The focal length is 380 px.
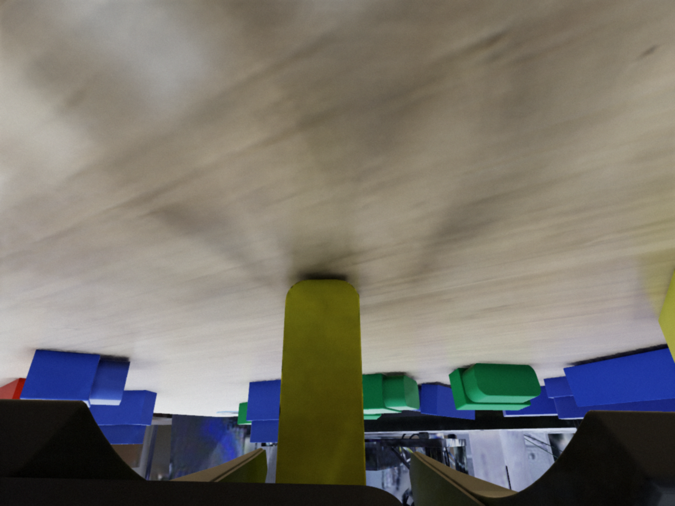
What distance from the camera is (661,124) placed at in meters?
0.08

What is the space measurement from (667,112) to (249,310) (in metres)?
0.17

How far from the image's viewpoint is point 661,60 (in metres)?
0.07

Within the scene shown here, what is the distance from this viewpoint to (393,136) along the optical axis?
82mm

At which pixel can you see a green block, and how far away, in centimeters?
[506, 381], 31.8 centimeters

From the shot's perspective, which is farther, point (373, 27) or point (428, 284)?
point (428, 284)

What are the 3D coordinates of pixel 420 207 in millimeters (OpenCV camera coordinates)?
(23, -13, 107)

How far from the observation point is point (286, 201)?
0.339 ft

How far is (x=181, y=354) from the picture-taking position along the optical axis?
27.9cm

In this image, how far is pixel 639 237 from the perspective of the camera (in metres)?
0.12

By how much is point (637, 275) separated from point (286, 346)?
14.2 centimetres

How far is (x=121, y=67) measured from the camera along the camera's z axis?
0.07 m

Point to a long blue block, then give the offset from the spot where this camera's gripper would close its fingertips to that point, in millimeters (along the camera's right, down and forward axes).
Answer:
(603, 385), offset (208, 24, 151)

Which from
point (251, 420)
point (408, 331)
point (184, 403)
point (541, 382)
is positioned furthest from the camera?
point (184, 403)

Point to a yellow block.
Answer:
(322,334)

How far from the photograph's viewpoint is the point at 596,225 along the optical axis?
0.12 meters

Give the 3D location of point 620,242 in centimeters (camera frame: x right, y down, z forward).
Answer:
(9.5, -0.3, 12.7)

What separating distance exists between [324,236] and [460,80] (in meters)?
0.06

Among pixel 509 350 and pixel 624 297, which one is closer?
pixel 624 297

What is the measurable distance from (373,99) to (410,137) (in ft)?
0.04
